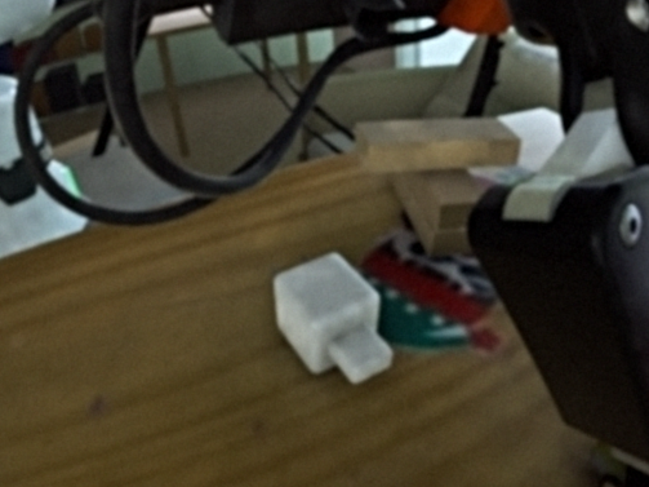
Calculate the distance from the charger @ (306, 299) to the small wooden block @ (423, 154).
Options: 5.3 centimetres | 9.3 centimetres | 16.6 centimetres
-> 9.3 centimetres
The small wooden block @ (423, 154): less than 30 centimetres from camera?
Options: No | Yes
-> Yes
Distance from camera: which is greater, point (150, 149) or the charger @ (306, 299)?
Options: the charger @ (306, 299) | point (150, 149)
-> the charger @ (306, 299)
